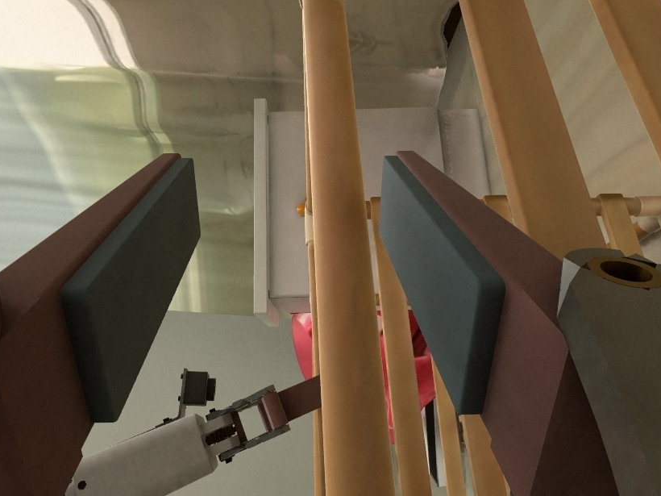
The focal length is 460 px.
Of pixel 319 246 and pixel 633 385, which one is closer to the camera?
pixel 633 385

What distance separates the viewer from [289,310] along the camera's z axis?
1054 millimetres

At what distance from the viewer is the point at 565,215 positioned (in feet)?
0.451

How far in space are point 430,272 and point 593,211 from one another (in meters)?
0.092

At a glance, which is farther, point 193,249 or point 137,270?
point 193,249

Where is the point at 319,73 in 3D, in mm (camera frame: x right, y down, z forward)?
(-4, -63, 165)

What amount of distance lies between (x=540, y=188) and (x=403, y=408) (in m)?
0.259

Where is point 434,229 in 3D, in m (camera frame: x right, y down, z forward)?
(0.015, -0.003, 0.068)

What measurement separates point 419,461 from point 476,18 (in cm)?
29.7

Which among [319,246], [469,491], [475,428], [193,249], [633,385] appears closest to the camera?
[633,385]

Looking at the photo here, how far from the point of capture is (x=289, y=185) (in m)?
0.875

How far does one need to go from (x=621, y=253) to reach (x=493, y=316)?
0.014m

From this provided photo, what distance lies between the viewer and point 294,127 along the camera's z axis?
904mm

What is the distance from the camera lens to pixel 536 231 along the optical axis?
0.135 m

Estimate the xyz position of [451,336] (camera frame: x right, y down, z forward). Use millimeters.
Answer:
(16, 12, 62)

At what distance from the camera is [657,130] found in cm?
15.4

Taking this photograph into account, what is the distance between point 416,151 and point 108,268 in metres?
0.889

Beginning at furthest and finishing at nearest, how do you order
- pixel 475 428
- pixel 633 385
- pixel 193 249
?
pixel 475 428, pixel 193 249, pixel 633 385

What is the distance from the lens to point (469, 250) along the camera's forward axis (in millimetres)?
60

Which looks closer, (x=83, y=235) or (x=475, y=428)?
(x=83, y=235)

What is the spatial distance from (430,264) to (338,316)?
0.203ft

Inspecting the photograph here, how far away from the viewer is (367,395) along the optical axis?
121 mm

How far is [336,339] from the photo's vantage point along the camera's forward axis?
0.416ft
